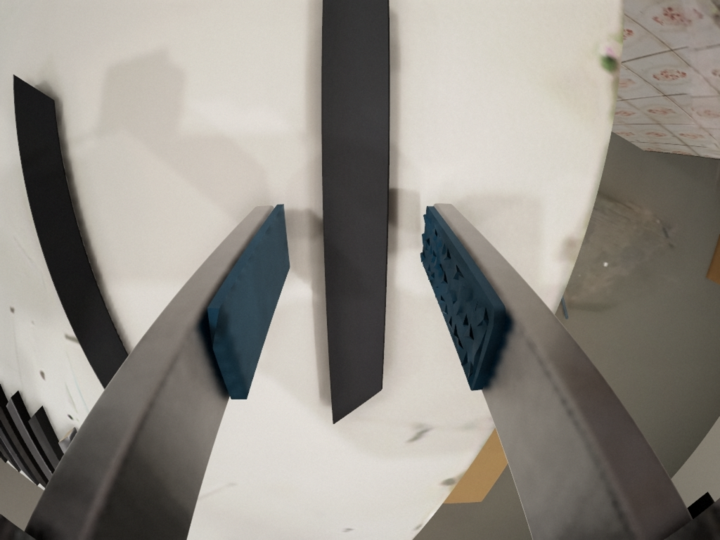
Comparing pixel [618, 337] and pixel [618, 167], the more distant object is pixel [618, 337].
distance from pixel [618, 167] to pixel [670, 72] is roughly 645 mm
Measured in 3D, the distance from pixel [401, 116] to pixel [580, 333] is 1364 mm.
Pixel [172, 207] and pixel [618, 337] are 1587 mm apart.
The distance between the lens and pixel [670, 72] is 345 mm.
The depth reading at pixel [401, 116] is 96 mm.
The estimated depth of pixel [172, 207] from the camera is 105 mm.
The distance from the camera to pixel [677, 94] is 395 mm.
